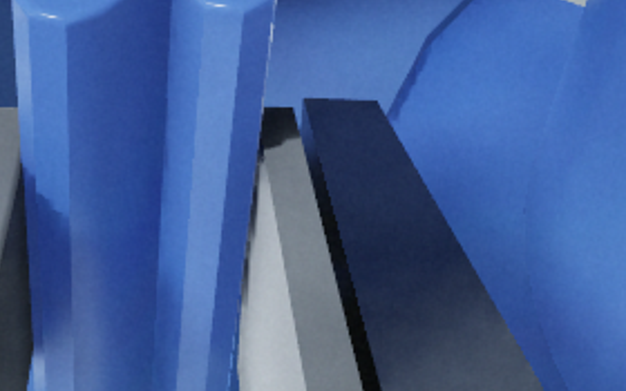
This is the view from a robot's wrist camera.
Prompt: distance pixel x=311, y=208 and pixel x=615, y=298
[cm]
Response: 3.6

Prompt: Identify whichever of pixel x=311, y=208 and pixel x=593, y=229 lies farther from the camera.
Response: pixel x=593, y=229

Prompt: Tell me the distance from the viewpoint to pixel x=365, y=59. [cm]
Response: 12.0

